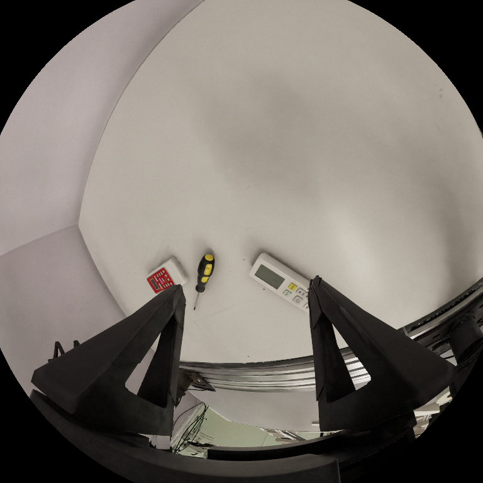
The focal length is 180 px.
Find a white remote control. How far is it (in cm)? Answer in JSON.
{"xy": [278, 279], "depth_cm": 23.6}
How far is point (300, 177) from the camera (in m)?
0.199
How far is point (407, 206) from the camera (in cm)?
15.0
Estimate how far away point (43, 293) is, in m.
0.373
